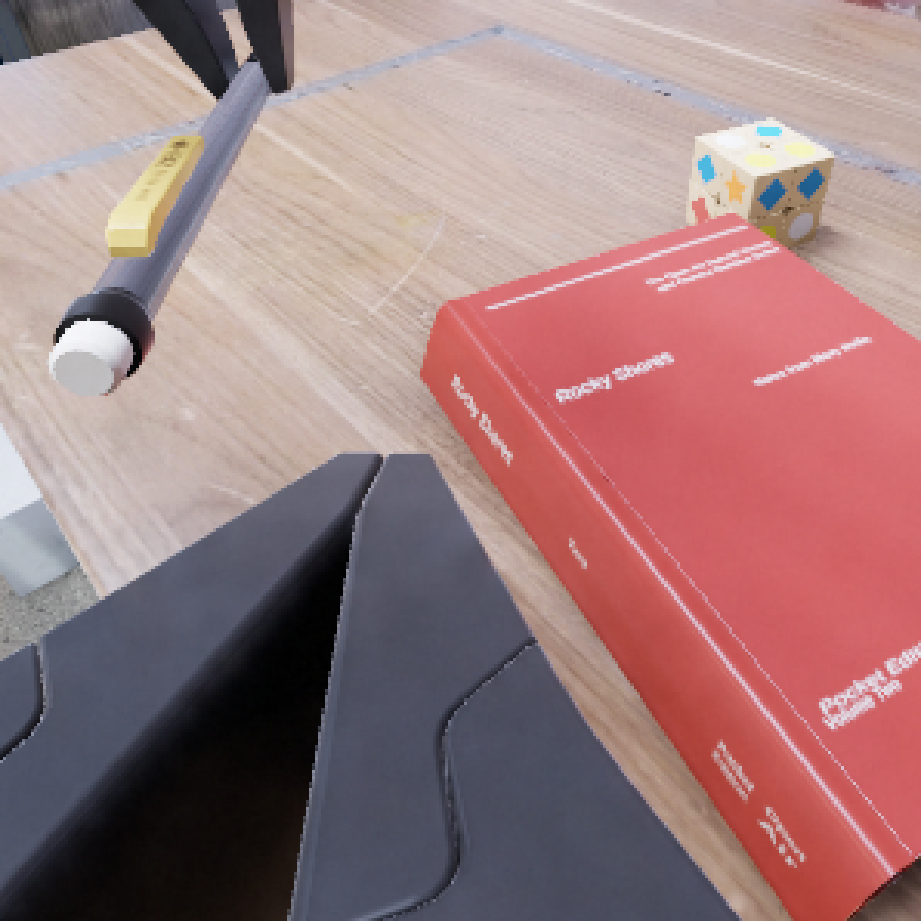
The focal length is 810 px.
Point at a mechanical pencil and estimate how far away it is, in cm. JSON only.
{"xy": [115, 329], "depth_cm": 9.4}
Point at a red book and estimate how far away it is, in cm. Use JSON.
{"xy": [823, 619], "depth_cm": 21.7}
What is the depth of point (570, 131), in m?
0.535
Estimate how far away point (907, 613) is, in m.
0.218
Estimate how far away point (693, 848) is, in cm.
21.0
